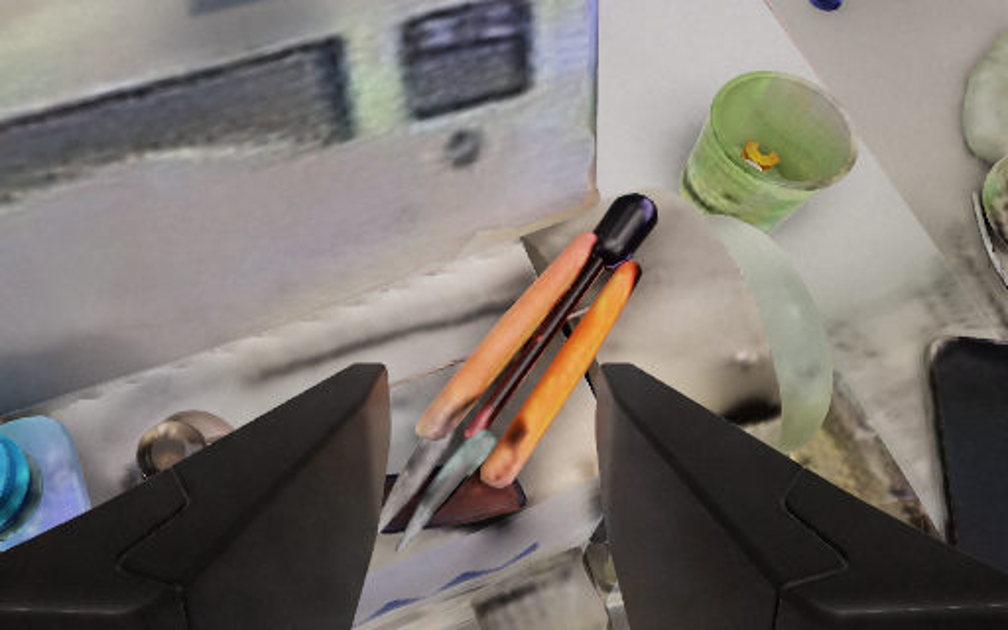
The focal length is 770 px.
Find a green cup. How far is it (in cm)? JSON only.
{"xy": [802, 172], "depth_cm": 44.8}
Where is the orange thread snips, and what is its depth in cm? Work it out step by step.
Location: (632, 217)
Edge pixels: (409, 520), (657, 210)
Apparent span = sqrt((657 - 409)**2 + (520 - 210)**2) = 397 px
True span ~ 9.8 cm
Distance from the camera = focal length * true span / apparent span = 770 * 9.8 / 397 = 19.0 cm
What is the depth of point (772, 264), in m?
0.224
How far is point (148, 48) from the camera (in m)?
0.143
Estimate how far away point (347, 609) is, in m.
0.078
